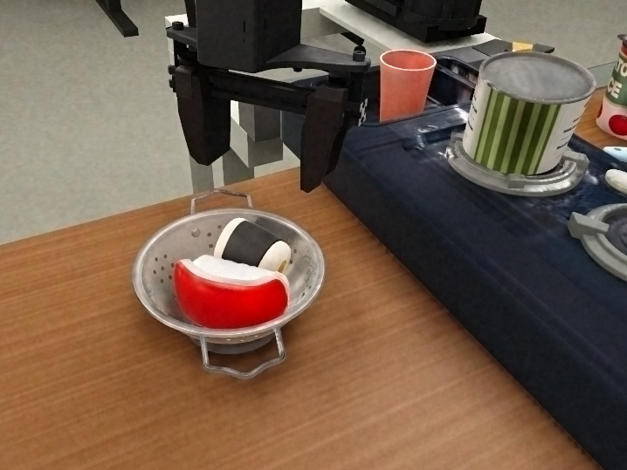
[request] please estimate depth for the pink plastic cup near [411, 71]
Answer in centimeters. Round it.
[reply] ~42 centimeters.
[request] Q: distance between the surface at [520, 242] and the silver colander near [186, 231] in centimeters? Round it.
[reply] ~18 centimeters.
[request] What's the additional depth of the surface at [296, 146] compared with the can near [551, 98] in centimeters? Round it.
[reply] ~13 centimeters.
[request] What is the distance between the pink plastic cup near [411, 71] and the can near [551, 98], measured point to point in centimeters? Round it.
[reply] ~12 centimeters.
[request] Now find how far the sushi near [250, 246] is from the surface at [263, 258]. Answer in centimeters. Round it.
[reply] ~1 centimeter.
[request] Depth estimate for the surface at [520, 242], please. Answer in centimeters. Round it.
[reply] ~31 centimeters.
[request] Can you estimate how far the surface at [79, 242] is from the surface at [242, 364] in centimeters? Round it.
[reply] ~15 centimeters.
